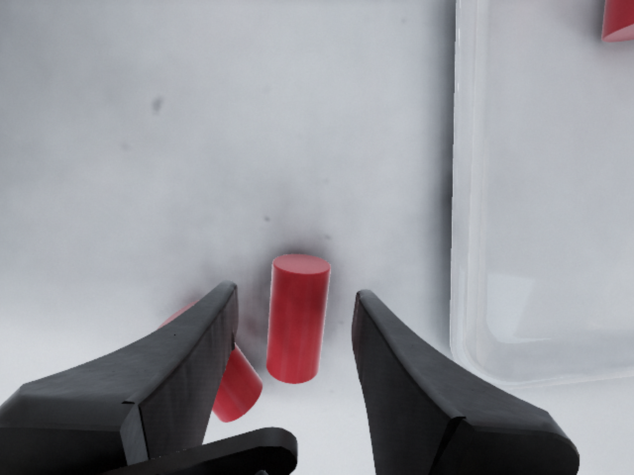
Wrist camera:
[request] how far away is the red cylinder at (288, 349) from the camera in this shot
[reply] Around 121mm.
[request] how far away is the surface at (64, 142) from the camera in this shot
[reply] Around 118mm.
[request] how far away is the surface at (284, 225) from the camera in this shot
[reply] Around 132mm.
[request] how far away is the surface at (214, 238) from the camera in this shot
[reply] Around 132mm.
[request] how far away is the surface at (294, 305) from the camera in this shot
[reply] Around 116mm.
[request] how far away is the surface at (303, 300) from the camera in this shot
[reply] Around 115mm.
